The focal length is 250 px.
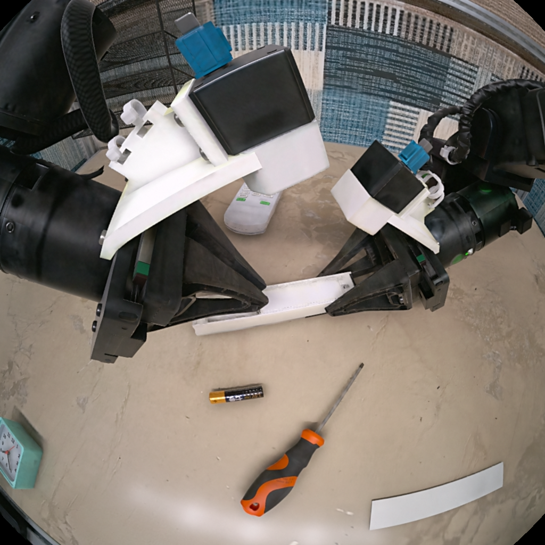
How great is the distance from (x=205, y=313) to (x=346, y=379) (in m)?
0.131

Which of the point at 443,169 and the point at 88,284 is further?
the point at 443,169

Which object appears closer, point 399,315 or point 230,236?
point 399,315

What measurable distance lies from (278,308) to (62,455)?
0.269 m

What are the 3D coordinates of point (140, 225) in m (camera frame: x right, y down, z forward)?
(-0.045, -0.016, 0.075)

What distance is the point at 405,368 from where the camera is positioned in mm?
194

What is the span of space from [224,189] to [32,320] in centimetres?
33.8

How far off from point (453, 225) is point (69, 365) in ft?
1.271

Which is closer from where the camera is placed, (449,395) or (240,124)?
(240,124)

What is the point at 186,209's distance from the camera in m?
0.115

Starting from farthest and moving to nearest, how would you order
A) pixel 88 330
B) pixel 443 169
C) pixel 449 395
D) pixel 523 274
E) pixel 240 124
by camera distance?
pixel 523 274
pixel 88 330
pixel 443 169
pixel 449 395
pixel 240 124

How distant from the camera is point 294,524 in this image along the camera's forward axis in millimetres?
121

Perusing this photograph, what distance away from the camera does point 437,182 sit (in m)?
0.205

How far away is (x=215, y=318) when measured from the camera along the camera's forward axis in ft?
0.713

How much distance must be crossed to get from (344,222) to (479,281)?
0.657 feet

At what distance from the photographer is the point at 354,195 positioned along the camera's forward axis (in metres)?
0.132

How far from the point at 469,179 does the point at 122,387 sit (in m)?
0.390

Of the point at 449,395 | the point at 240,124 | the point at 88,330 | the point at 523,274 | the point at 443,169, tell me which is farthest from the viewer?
the point at 523,274

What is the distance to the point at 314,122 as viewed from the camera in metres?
0.066

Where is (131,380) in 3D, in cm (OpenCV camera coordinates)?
(-13.0, 10.0, 19.0)

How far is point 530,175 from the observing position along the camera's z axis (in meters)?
0.119

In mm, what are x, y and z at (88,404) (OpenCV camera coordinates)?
(-177, 127, 172)

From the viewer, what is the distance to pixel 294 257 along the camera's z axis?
27.1cm
